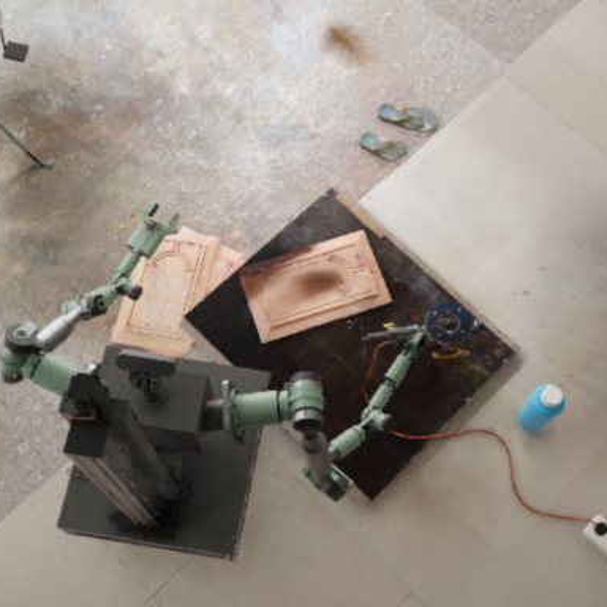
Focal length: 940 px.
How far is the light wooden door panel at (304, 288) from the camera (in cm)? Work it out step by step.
Physical size ~ 49.9 cm
Endpoints: (249, 306), (377, 265)
Apparent size = sqrt((377 - 249)**2 + (306 - 265)**2) = 134 px
Depth = focal length * physical size / apparent size = 940 * 49.9 / 134 = 350.0 cm
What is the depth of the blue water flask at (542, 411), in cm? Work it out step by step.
Physical size ~ 11.1 cm
Endpoints: (527, 399), (554, 420)
Apparent size = sqrt((554 - 527)**2 + (420 - 399)**2) = 34 px
Depth = focal length * physical size / apparent size = 940 * 11.1 / 34 = 306.9 cm
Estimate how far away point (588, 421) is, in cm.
337.5
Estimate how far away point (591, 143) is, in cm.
382.6
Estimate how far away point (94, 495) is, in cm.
280.7
